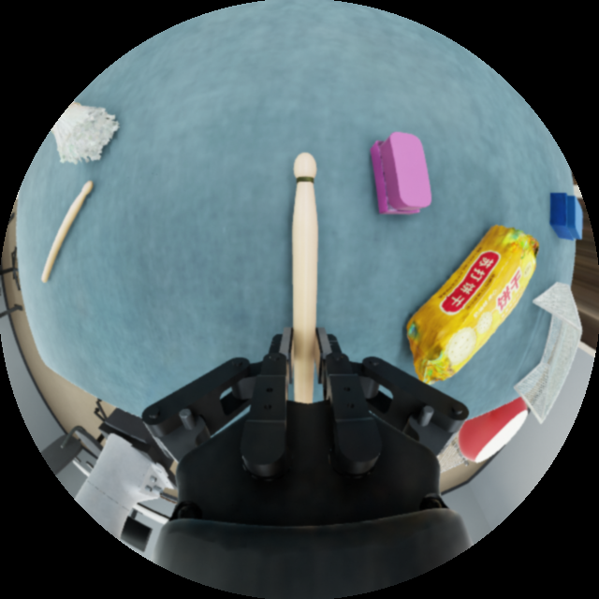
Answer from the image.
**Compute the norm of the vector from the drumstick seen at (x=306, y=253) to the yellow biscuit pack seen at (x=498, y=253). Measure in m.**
That's roughly 0.180m.

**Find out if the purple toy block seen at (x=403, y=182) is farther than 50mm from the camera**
yes

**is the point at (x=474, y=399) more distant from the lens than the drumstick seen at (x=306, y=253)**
yes

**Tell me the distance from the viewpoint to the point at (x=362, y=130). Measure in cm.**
Roughly 13.6cm from the viewpoint.

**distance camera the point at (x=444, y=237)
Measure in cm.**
I'd say 16.3cm.

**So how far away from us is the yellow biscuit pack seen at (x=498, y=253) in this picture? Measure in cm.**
12.5cm from the camera.

